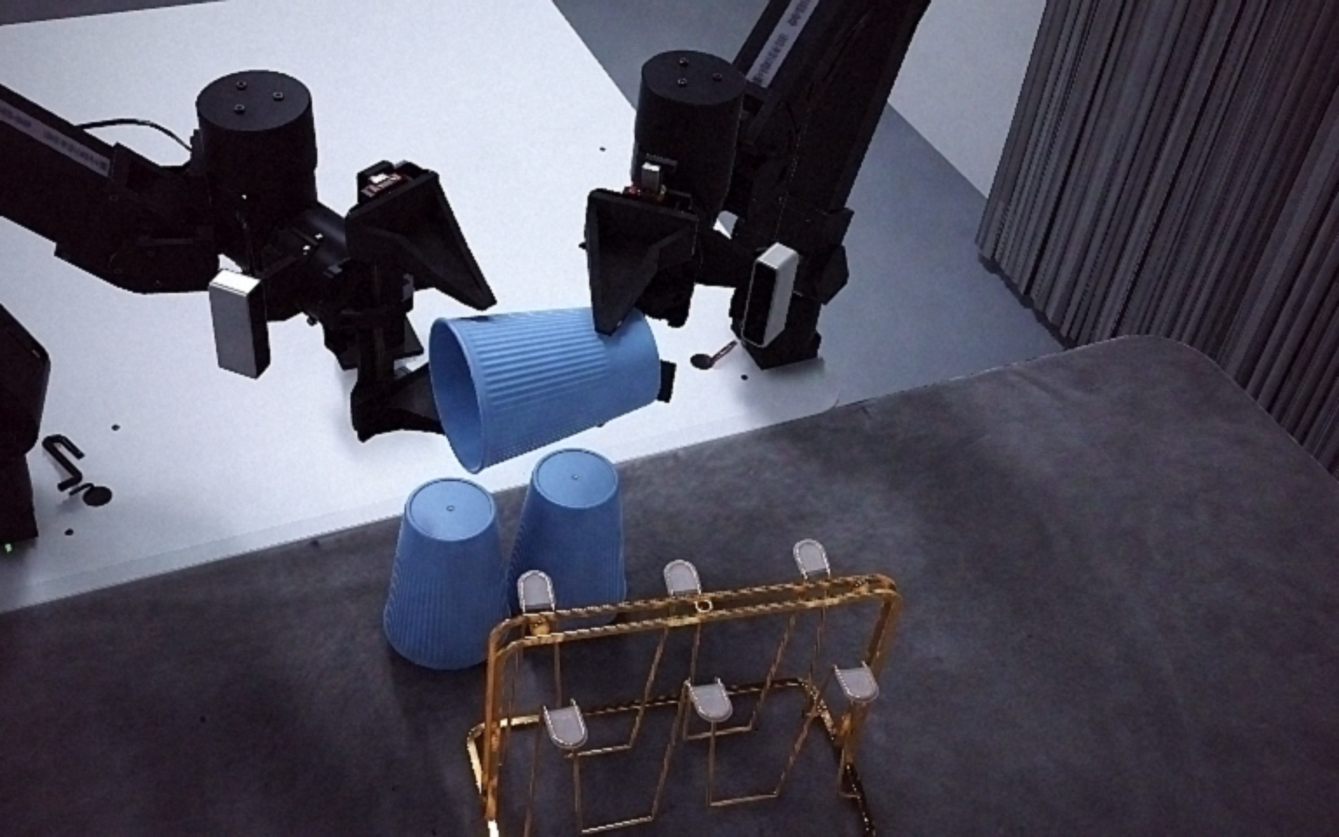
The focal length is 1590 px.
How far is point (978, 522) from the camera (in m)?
1.18
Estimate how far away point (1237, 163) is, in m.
2.16
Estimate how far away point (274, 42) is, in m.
1.54
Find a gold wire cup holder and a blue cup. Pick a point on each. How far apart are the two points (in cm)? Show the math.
Gold wire cup holder: pixel (713, 696), depth ~ 85.4 cm
Blue cup: pixel (468, 560), depth ~ 97.8 cm
Difference across the image ~ 16.0 cm
Depth difference = 97.8 - 85.4 = 12.4 cm
Distance = sqrt(difference across the image**2 + depth difference**2) = sqrt(16.0**2 + 12.4**2) = 20.2 cm
